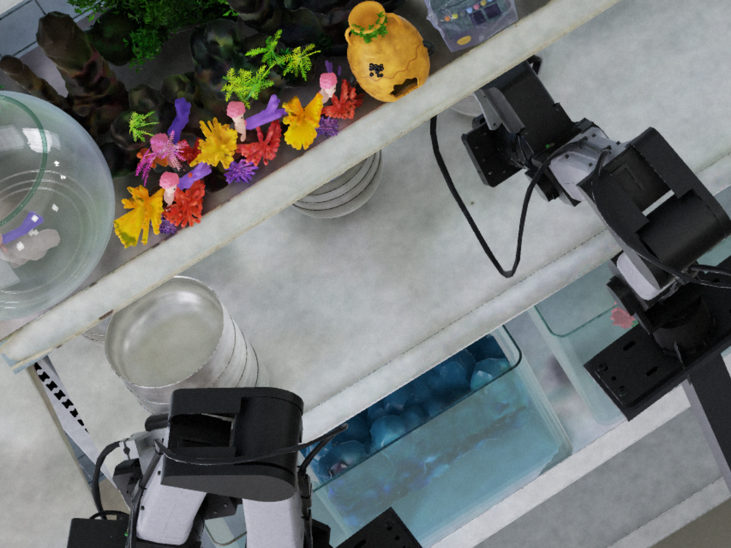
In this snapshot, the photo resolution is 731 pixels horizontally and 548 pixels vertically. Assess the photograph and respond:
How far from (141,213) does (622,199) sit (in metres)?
0.48

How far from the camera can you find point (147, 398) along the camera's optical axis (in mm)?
3363

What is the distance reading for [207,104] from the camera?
10.533 ft

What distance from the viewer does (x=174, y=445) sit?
304.2 centimetres

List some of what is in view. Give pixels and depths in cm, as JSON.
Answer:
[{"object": "colorful coral ornament", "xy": [313, 120], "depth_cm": 315.0}]

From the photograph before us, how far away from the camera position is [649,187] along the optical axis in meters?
3.06

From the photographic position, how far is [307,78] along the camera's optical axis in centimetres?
321.0

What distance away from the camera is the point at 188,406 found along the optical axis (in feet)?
9.95

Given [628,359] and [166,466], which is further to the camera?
[628,359]

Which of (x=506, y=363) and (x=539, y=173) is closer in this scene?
(x=539, y=173)

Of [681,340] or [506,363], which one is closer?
[681,340]

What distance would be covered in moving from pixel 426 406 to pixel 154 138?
73.6 centimetres

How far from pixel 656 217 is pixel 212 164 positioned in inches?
17.51

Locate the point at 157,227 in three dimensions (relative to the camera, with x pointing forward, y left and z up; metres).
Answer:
(3.145, 0.203, 0.045)

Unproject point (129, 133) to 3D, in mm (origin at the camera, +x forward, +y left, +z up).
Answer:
(3152, 230, 137)

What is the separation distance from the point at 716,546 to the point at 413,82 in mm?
1512

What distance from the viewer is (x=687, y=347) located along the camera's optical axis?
10.980 feet

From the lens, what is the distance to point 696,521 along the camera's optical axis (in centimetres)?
452.8
